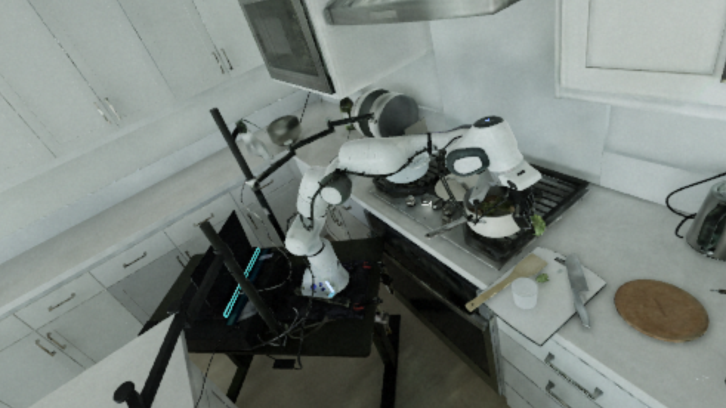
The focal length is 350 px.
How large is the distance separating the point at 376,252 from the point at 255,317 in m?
0.613

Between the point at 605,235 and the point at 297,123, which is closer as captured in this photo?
the point at 605,235

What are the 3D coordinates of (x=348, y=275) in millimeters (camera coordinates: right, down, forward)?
(-72, 312, 1565)

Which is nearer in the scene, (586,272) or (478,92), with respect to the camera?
(586,272)

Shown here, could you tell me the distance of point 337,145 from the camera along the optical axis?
2.261m

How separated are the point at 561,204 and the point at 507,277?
36.0cm

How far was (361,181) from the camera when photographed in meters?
1.850

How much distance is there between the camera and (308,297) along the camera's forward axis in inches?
62.12

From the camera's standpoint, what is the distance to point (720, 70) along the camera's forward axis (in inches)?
26.87

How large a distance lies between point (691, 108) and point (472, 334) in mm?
1071

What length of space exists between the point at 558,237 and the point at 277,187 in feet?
6.059

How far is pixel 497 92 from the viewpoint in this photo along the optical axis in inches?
59.09

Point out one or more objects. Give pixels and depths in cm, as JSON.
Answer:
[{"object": "oven door", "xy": [450, 323], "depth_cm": 164.6}, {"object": "brown round board", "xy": [670, 303], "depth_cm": 97.2}, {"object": "white cutting board", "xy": [555, 291], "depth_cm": 108.0}]

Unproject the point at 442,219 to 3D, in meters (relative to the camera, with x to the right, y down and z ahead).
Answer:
(0.306, 0.057, 1.394)

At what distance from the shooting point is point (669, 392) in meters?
0.839

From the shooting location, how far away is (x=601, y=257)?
1136 millimetres

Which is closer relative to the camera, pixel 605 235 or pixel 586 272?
pixel 586 272

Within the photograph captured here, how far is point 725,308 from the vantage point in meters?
0.941
